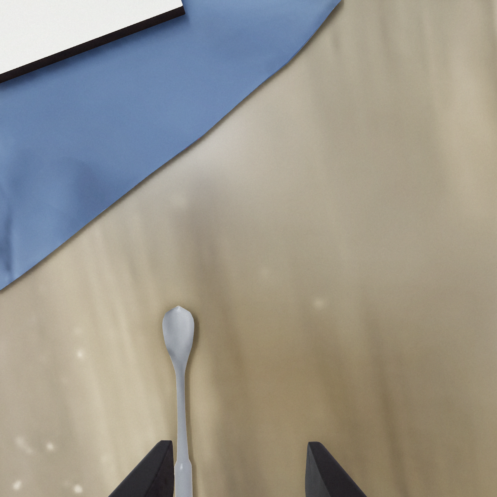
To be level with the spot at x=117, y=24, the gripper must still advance 4.7 centimetres.
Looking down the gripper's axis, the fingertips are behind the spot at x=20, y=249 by 3.8 centimetres.
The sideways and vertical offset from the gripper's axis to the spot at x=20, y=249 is 6.6 centimetres to the left and 4.2 centimetres up.
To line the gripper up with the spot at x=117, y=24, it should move 3.3 centimetres to the left and 10.4 centimetres up.
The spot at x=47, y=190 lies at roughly 12.6 centimetres from the camera.
